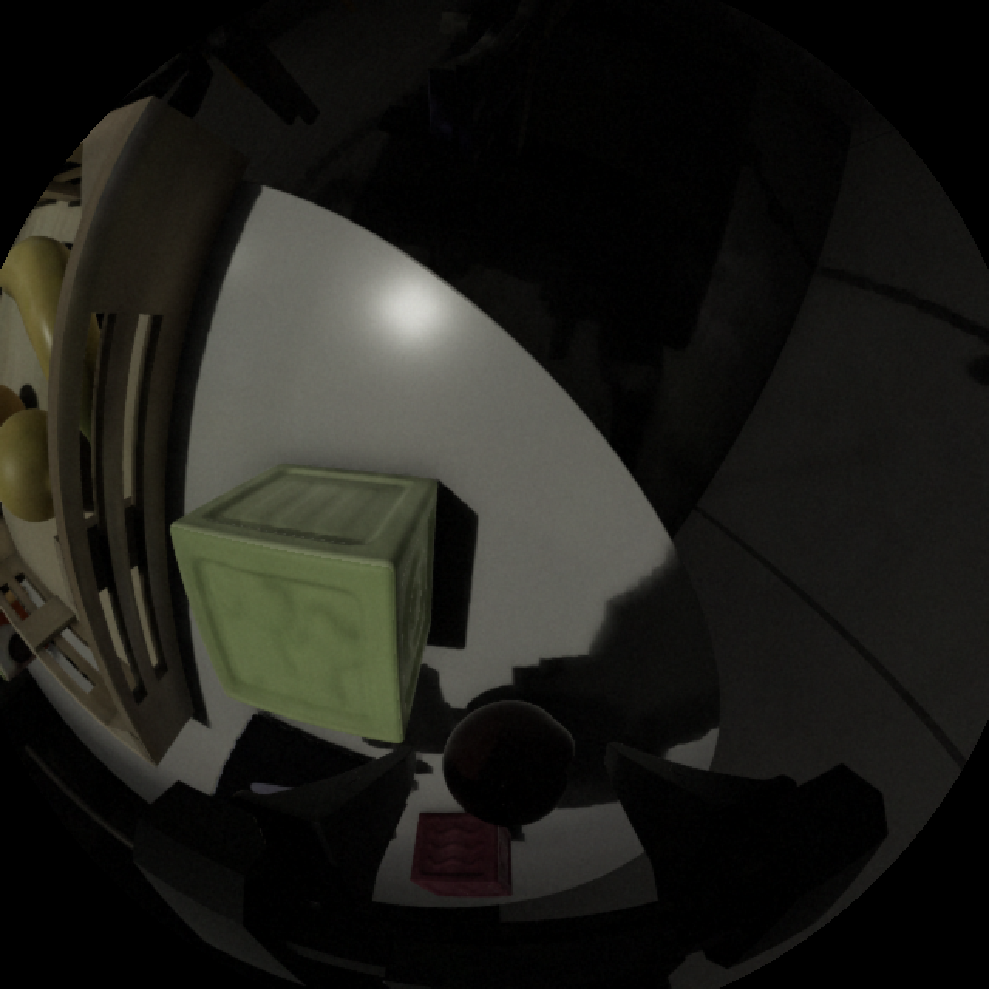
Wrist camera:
Which way must you shift to be aligned with the point at (569, 833): left or right? Use a full sentence.
=> To reach the point at (569, 833), the hand has to go right.
aligned with the point at (322, 737) within 2 inches? Write 1 for yes and 0 for no.
=> 0
Euclidean distance, fingertips → the crimson cube at (448, 858)? Report lengths in inches. Use a full sentence.
=> The straight-line distance between the gripper tips and the crimson cube at (448, 858) is 4.7 inches.
Where does the point at (672, 655) sit laterally compared with the fingertips? Report lengths in inches. Use a full sentence.
=> To line the gripper up with the point at (672, 655), it needs to move 2.6 inches right.
